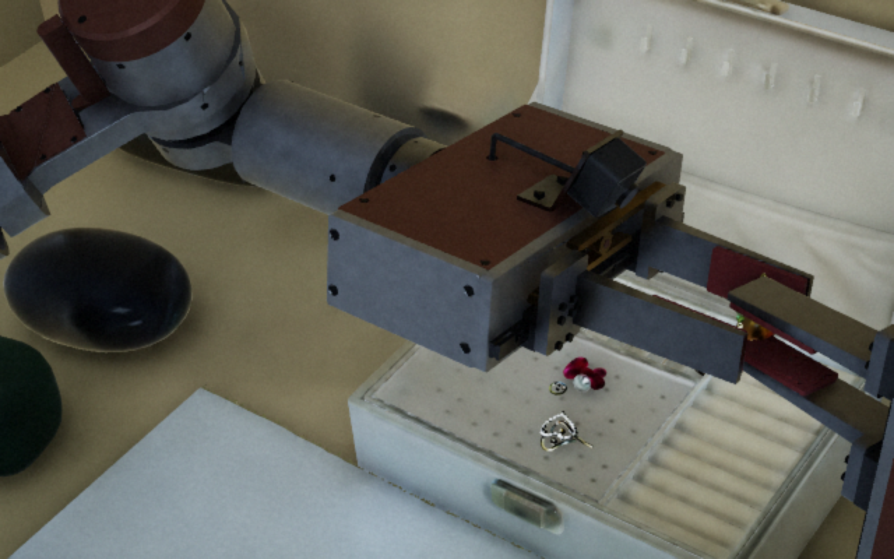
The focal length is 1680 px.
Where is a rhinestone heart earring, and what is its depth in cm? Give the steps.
Position in the image: (552, 433)
Endpoints: (548, 451), (576, 428)
Apparent span = √((576 - 548)² + (451 - 428)²) = 36 px
True span ≈ 1.9 cm
Distance = focal length · true span / apparent span = 1680 · 1.9 / 36 = 88.7 cm
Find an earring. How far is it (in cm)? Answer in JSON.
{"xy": [588, 379], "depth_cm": 88.2}
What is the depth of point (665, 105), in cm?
93.2
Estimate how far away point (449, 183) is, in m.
0.72
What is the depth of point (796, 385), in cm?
65.1
